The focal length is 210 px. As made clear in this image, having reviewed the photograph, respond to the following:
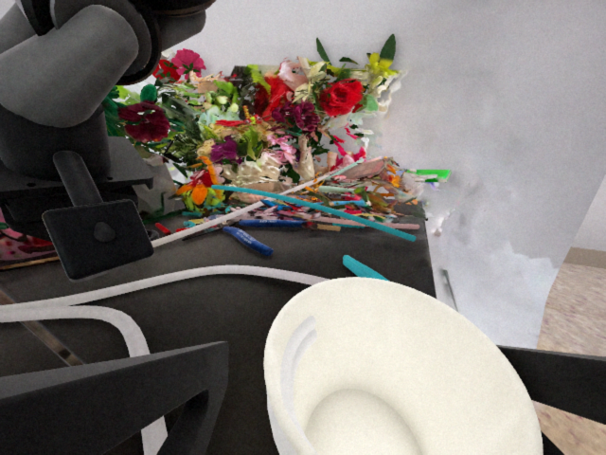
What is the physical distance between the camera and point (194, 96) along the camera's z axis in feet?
1.425

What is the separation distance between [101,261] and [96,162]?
0.085 metres

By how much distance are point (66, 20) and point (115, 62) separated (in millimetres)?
21

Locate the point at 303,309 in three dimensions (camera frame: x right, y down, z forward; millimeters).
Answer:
(0, 28, 73)

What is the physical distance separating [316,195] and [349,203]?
5.2cm

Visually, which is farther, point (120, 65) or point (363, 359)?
point (120, 65)

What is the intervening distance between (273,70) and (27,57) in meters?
0.426

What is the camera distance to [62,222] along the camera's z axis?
4.67 inches

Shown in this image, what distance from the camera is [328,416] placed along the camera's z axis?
0.081 m

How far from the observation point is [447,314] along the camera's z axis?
65 mm

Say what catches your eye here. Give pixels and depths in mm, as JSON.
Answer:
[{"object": "curved white pipe cleaner", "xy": [137, 342], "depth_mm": 102}, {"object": "long turquoise pipe cleaner", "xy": [346, 215], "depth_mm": 240}]

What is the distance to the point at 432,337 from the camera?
69mm

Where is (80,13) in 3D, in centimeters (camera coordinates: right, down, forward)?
(-10.9, -10.5, 10.4)

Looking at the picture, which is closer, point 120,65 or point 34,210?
point 120,65

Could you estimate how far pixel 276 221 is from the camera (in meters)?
0.280

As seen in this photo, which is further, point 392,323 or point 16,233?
point 16,233

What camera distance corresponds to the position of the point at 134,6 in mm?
116

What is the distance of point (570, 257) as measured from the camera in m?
1.111
